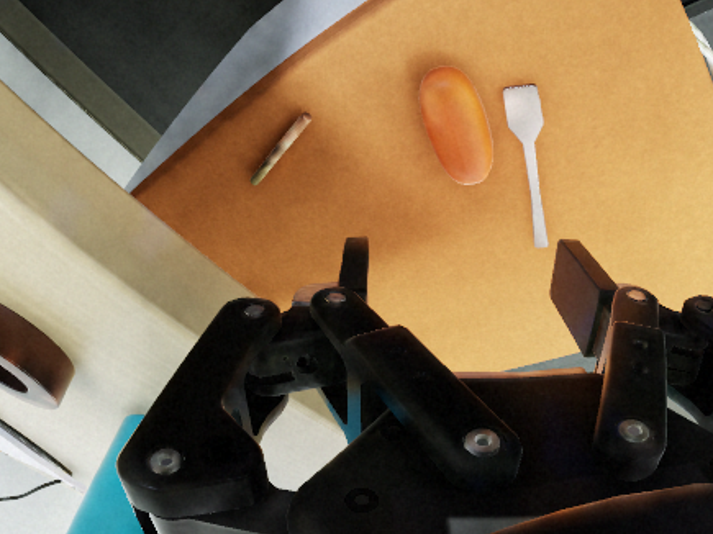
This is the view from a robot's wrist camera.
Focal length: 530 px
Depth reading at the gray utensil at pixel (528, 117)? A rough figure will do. 32 centimetres
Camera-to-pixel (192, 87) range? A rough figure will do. 102 centimetres
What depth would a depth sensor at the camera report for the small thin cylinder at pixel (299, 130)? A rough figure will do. 36 centimetres
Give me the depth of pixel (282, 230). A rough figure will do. 46 centimetres
